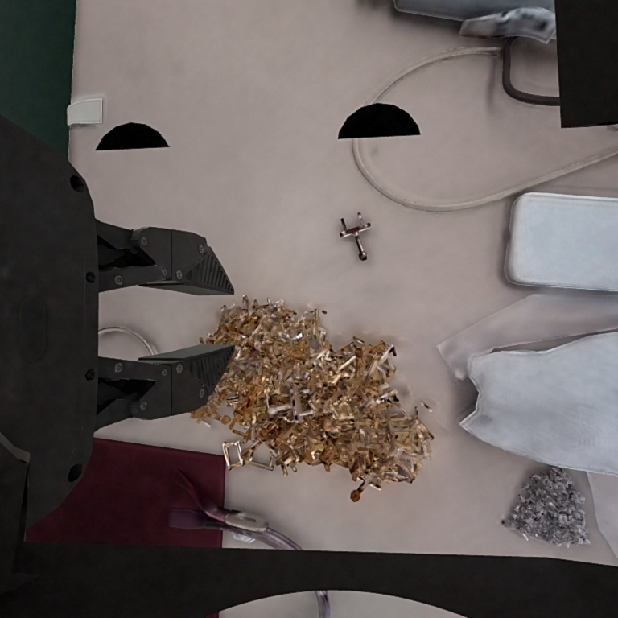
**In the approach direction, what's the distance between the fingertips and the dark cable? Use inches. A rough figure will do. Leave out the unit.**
1

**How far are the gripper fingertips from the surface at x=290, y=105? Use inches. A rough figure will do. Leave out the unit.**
8

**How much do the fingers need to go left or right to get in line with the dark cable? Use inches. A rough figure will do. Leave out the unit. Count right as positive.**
9

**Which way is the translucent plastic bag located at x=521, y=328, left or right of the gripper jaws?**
right

